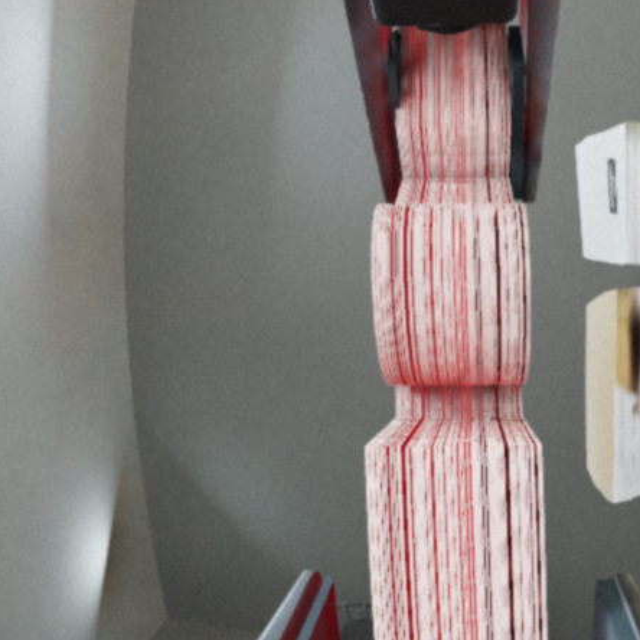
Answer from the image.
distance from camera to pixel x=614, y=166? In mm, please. ~1214 mm
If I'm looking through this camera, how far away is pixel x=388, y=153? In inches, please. ~6.4 in
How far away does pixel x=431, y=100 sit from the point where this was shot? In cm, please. ~15.2 cm
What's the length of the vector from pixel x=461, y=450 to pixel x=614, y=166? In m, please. ~1.295 m
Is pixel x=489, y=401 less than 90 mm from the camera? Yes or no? No
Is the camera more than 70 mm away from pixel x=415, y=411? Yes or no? Yes
